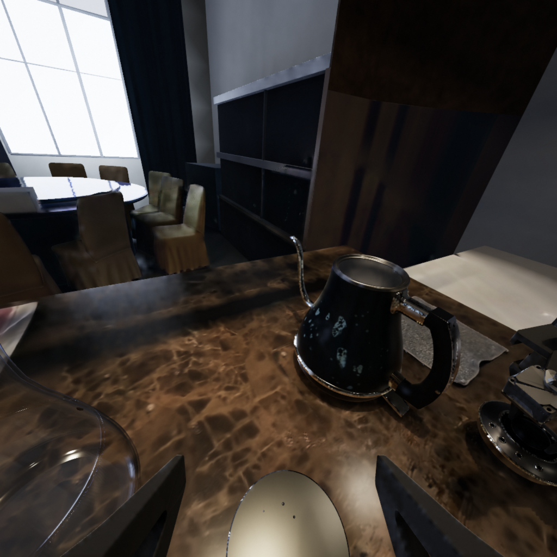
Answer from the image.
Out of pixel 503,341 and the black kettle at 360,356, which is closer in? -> the black kettle at 360,356
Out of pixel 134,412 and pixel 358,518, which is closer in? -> pixel 358,518
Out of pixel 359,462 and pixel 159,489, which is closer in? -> pixel 159,489
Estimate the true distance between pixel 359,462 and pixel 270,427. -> 10.4 cm
